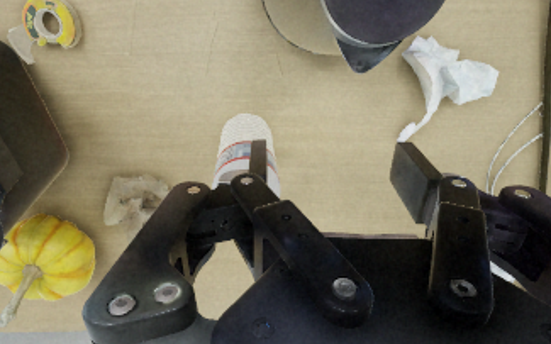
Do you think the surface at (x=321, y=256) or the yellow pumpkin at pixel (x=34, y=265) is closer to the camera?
the surface at (x=321, y=256)
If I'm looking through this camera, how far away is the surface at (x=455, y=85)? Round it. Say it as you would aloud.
thirty-nine centimetres
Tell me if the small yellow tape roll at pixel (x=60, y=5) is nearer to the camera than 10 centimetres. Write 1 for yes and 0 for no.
0
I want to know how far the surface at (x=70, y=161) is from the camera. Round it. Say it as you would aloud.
forty-three centimetres
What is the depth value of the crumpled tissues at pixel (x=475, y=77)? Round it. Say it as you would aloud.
thirty-eight centimetres
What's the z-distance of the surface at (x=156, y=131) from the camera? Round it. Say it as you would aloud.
forty-two centimetres
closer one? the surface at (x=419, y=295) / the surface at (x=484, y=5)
the surface at (x=419, y=295)
